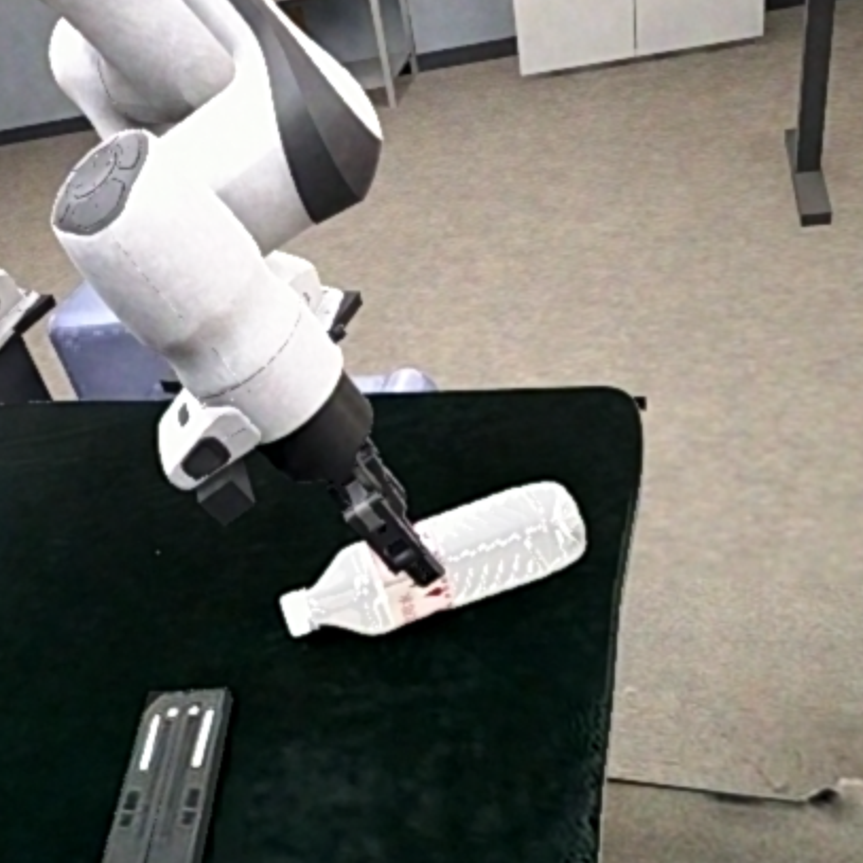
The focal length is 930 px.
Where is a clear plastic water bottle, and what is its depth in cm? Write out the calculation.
Pixel: (357, 579)
Opposite edges: (303, 611), (578, 515)
Size in pixels = sqrt((578 - 303)**2 + (611 - 515)**2) = 291 px
Real size ~ 21.2 cm
Depth = focal length * real size / size in pixels = 930 * 21.2 / 291 = 67.8 cm
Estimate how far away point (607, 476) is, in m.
0.775
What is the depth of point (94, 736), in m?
0.694
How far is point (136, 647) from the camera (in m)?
0.757
